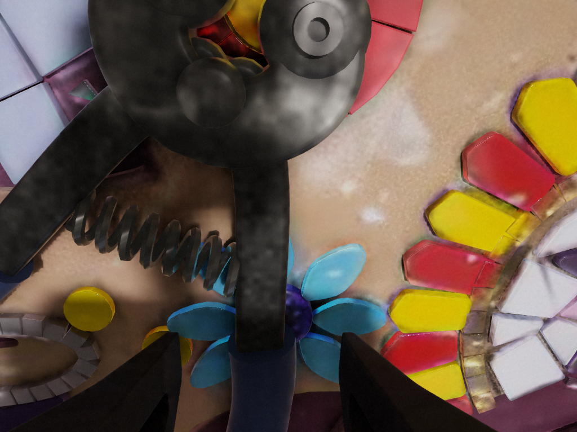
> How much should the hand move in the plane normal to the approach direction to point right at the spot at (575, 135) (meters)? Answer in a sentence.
The in-plane displacement from the gripper axis to the spot at (575, 135) amounts to 0.075 m to the right and 0.053 m up.
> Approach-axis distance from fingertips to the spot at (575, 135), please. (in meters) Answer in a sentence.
The forward offset of the spot at (575, 135) from the gripper's fingertips along the approach axis is 0.011 m.
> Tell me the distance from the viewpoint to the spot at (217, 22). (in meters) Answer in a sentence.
In camera coordinates, the spot at (217, 22) has a depth of 0.094 m.
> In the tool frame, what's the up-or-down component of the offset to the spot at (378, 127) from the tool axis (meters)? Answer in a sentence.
The gripper-frame vertical offset from the gripper line to the spot at (378, 127) comes out to 0.054 m up.
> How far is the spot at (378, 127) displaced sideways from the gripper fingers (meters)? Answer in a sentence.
The off-center distance of the spot at (378, 127) from the gripper centerline is 0.029 m to the right.
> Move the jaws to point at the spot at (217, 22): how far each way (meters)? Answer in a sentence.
To center the spot at (217, 22) on the tool axis, the gripper moves 0.008 m to the left and 0.077 m up.
